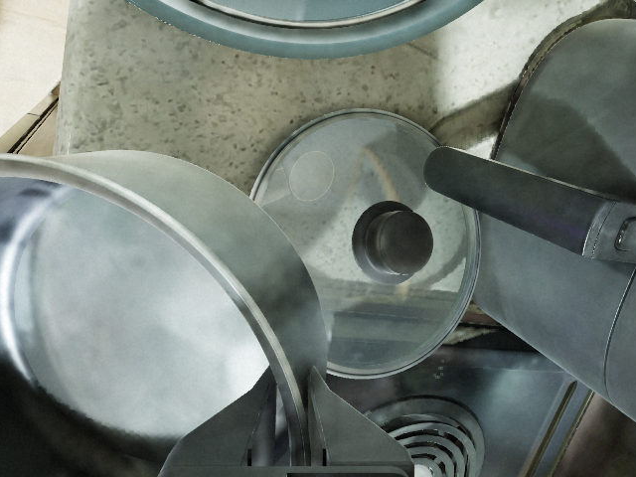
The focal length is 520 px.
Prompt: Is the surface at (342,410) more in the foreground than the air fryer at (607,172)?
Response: yes

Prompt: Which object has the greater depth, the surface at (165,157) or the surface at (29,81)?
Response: surface at (29,81)

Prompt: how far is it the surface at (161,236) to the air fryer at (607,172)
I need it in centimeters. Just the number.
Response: 26.8

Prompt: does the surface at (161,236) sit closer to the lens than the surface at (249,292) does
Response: no

